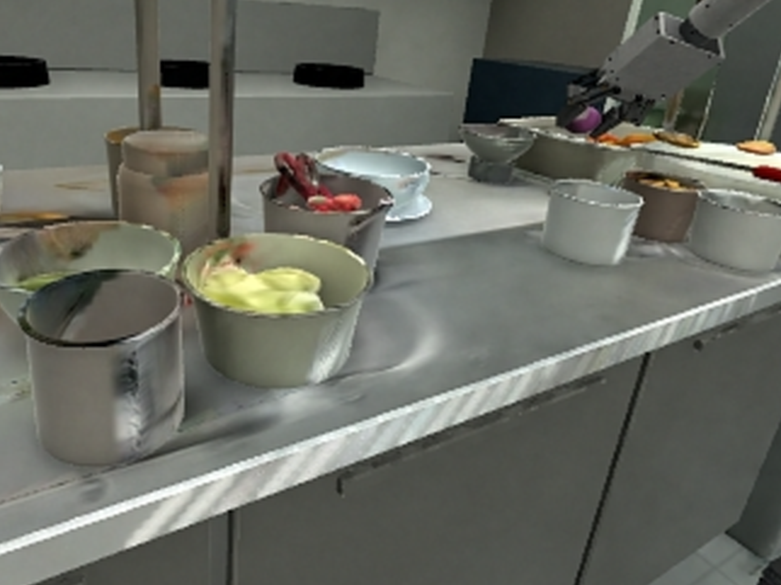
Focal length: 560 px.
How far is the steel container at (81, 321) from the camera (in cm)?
41.4
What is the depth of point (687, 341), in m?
0.816
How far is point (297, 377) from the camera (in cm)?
47.8
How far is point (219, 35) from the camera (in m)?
0.533
